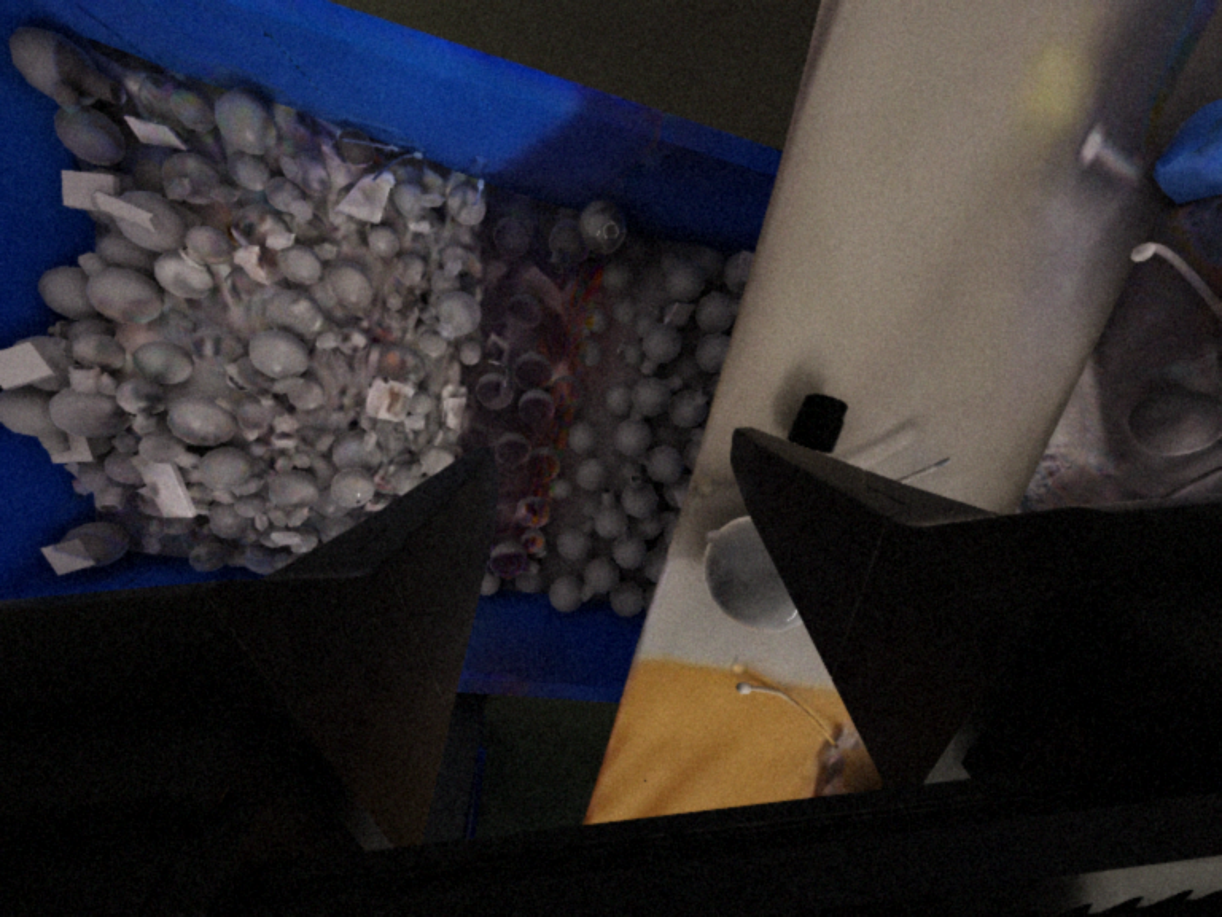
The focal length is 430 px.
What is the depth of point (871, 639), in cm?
6.8
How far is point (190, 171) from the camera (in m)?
0.28
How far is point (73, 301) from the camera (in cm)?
28.3
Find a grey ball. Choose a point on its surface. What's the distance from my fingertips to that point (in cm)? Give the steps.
Where the fingertips would meet: pixel (615, 456), depth ~ 11.1 cm
Grey ball: pixel (605, 225), depth ~ 33.4 cm
Ahead = object depth - fingertip depth = 33.4 - 11.1 = 22.3 cm
Right of the fingertips ~ -0.5 cm
Down from the fingertips ~ -18.0 cm
Distance = sqrt(ahead**2 + right**2 + down**2) = sqrt(22.3**2 + (-0.5)**2 + (-18.0)**2) = 28.7 cm
